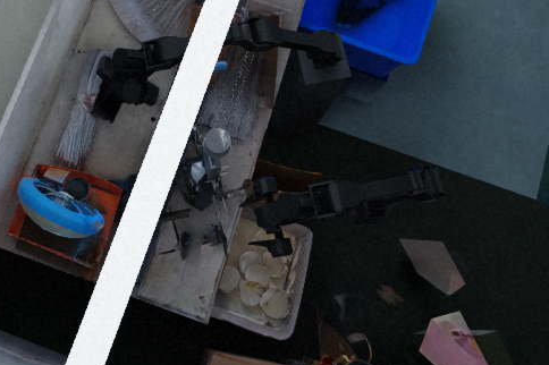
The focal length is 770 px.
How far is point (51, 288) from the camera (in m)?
2.73
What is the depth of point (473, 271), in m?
2.78
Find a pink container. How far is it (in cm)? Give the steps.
Location: (442, 332)
Edge pixels: (430, 360), (473, 337)
Span in pixels = sqrt((473 - 430)**2 + (360 - 337)**2) = 49 px
Physical span ~ 13.4 cm
Distance from the camera = focal length * physical span / span in pixels = 770 * 13.4 / 49 = 210.6 cm
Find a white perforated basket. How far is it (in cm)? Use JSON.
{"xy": [294, 277], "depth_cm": 234.1}
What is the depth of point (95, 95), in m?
2.16
